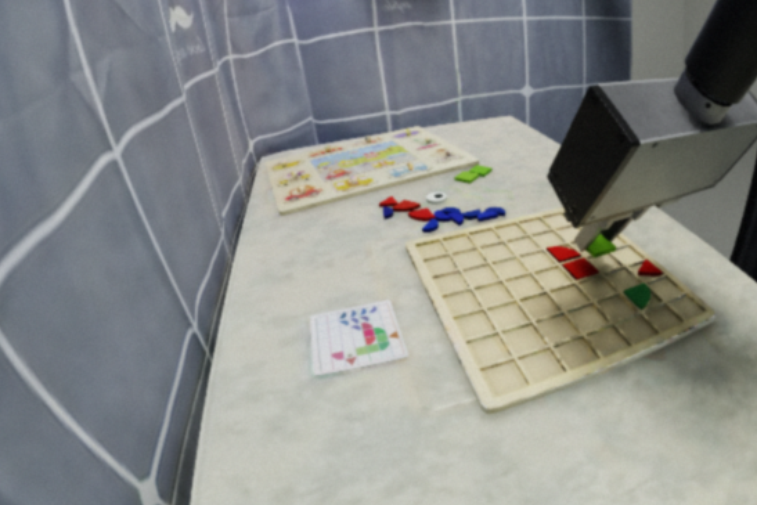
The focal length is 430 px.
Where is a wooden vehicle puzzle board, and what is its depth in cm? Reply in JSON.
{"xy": [342, 169], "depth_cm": 63.7}
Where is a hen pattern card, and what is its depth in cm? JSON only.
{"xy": [366, 345], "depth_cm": 31.9}
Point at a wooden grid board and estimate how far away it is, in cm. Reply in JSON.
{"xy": [544, 341], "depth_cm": 29.3}
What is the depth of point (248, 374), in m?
0.303
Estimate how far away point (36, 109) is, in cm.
16.4
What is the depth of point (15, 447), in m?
0.105
